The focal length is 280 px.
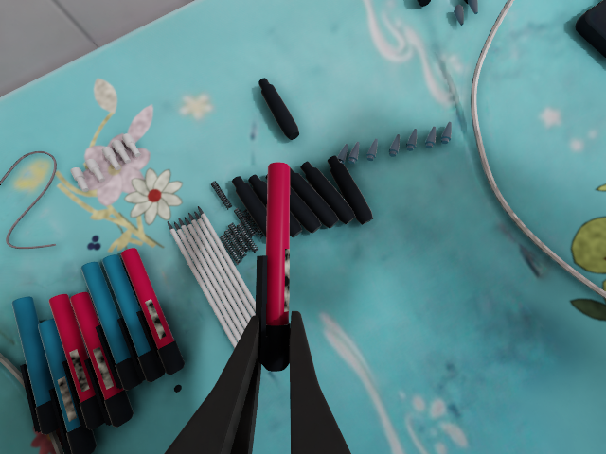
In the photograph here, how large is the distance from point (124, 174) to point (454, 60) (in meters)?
0.262

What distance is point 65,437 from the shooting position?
16.2 cm

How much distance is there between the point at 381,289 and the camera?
7.07 inches

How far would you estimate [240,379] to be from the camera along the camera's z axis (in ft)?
0.263

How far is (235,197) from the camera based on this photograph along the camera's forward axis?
0.196 m

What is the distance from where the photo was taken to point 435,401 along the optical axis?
166mm

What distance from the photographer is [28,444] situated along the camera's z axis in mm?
170

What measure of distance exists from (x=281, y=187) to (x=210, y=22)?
0.649 ft

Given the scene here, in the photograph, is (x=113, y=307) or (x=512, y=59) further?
(x=512, y=59)

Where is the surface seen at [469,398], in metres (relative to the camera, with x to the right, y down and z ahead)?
(0.100, 0.103, 0.166)

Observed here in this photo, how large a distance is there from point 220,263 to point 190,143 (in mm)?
93

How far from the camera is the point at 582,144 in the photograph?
0.193 m

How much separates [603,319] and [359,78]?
0.743ft

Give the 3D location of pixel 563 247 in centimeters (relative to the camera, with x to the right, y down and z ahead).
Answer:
(17.1, 1.3, 18.0)

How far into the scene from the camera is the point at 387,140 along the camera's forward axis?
199 millimetres

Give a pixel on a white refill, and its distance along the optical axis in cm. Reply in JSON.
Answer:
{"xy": [225, 255], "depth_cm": 18.4}

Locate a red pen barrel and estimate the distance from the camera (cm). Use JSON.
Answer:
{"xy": [160, 340], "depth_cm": 16.8}

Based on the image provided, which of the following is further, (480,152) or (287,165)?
(480,152)

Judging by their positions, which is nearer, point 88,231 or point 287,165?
point 287,165

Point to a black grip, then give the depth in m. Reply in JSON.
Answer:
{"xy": [286, 118], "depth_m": 0.192}
